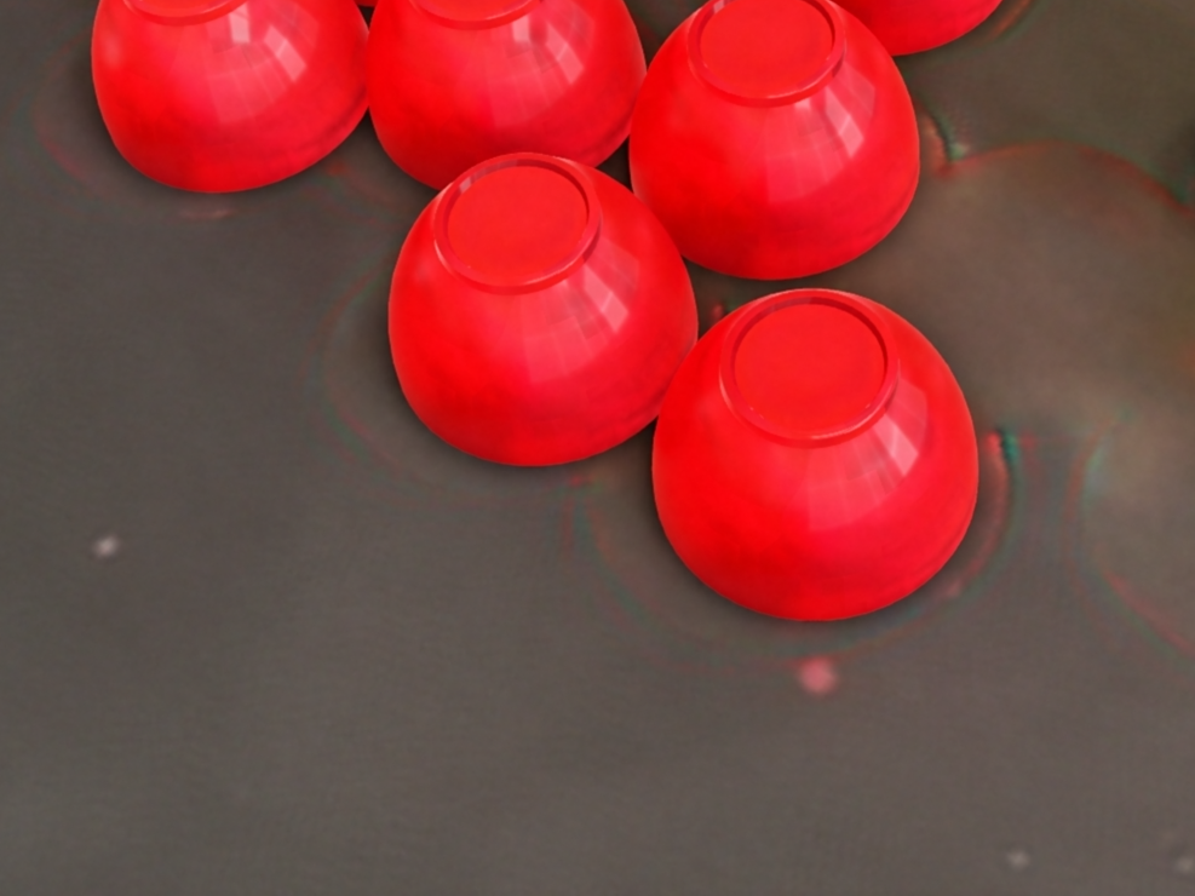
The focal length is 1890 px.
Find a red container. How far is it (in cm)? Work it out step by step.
Position in the image: (877, 477)
Opposite edges: (815, 289), (815, 619)
Size in pixels = 619 - 289 = 330 px
Real size ~ 4.0 cm
Distance from the camera = focal length * real size / size in pixels = 1890 * 4.0 / 330 = 22.9 cm
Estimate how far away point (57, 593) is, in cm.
24.0
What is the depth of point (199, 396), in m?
0.256
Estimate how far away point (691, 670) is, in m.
0.228
